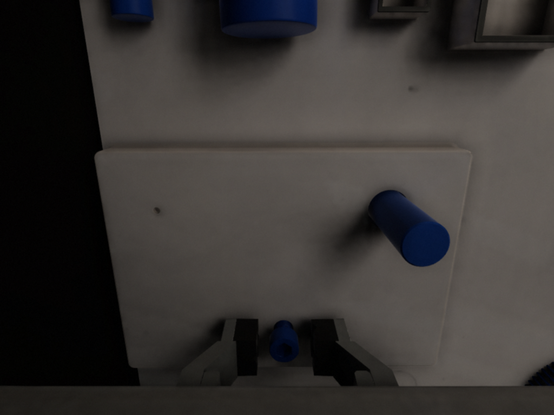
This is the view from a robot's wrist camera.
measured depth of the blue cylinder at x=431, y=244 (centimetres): 10.8
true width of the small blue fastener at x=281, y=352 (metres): 0.012
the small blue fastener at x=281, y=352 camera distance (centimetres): 14.9
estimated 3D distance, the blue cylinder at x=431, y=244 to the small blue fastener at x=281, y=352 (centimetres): 8.1
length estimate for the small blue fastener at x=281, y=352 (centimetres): 1.8
